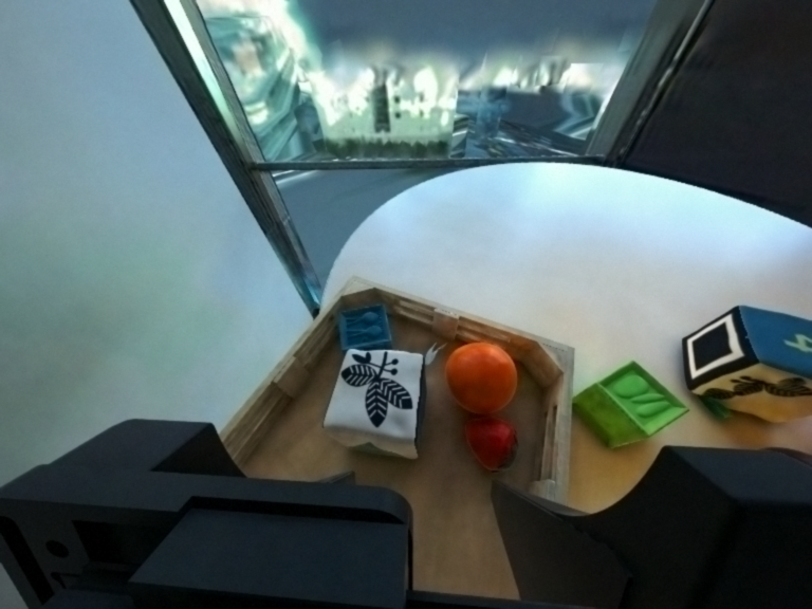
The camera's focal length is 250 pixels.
Q1. Teleop check — nudging the hand 130 mm forward, would it still be short of the green block @ column 617, row 408? (Y/N)
A1. N

Q2. In the wrist cam, what up/down offset separates the end effector's pointing axis from the toy cube @ column 753, row 364? Use a full sentence.
A2. The gripper-frame vertical offset from the gripper line to the toy cube @ column 753, row 364 comes out to 16 mm up.

Q3. Where is the green block @ column 617, row 408 left-right relative to the gripper fingers, and how far? Use a full sentence.
A3. The TCP must translate sideways to align with the green block @ column 617, row 408, by 183 mm to the right.

